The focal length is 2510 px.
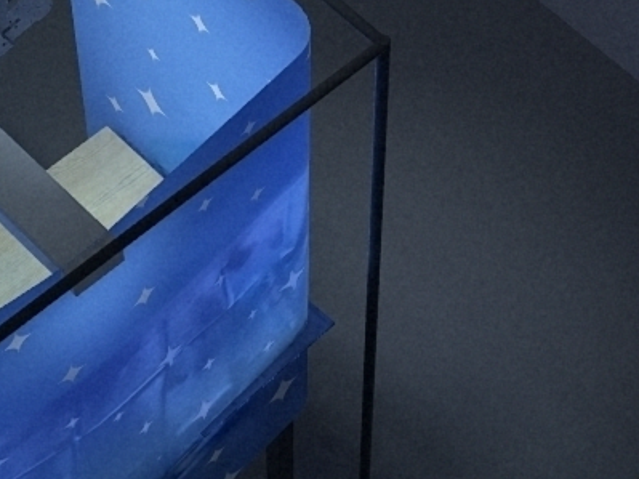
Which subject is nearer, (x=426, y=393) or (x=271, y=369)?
(x=271, y=369)

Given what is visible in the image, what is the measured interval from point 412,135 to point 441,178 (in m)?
0.13

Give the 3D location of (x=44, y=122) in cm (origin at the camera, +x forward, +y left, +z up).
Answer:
(569.7, 62.5, 26.5)

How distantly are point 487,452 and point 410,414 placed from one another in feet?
0.60

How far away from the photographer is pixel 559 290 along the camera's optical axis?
17.922 feet

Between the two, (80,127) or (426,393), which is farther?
(80,127)

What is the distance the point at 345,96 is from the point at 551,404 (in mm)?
906

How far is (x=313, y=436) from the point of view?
207.34 inches

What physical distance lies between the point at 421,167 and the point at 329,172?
0.21m

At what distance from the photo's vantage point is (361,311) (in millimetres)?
5432

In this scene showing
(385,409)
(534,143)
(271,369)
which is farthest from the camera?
(534,143)

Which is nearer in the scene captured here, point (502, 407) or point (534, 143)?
point (502, 407)

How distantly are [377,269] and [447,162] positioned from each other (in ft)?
4.35

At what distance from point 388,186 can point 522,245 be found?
331mm

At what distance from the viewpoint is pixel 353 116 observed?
571.0cm

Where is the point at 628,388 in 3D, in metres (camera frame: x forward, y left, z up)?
(5.333, -0.654, -0.315)

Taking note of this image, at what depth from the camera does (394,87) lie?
575.4cm

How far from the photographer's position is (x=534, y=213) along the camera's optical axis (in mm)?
5570

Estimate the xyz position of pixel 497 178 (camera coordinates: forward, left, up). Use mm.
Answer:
(5620, -396, 136)

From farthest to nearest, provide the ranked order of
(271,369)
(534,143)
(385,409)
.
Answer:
(534,143) > (385,409) > (271,369)

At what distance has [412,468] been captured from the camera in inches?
205.79

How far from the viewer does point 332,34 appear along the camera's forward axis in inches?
229.73

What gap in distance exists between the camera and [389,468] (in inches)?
205.78
